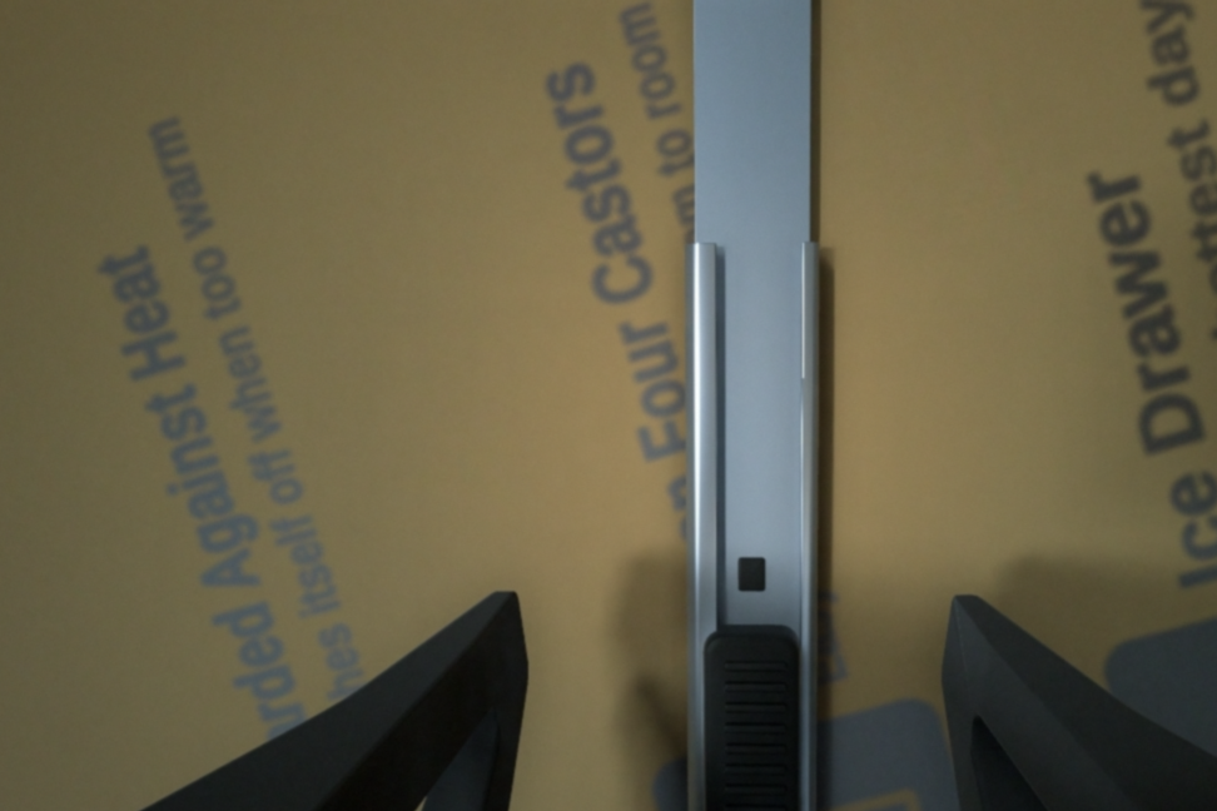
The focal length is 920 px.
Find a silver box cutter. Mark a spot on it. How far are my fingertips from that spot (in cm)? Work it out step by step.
Where the fingertips would meet: pixel (733, 631), depth ≈ 11.7 cm
Silver box cutter: pixel (750, 288), depth ≈ 13.1 cm
Ahead = object depth − fingertip depth = 13.1 − 11.7 = 1.4 cm
Right of the fingertips ≈ 0.3 cm
Down from the fingertips ≈ -4.6 cm
Straight-line distance = √(ahead² + right² + down²) = √(1.4² + 0.3² + (-4.6)²) = 4.8 cm
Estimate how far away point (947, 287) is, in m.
0.133
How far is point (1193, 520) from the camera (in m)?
0.134
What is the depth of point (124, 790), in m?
0.145
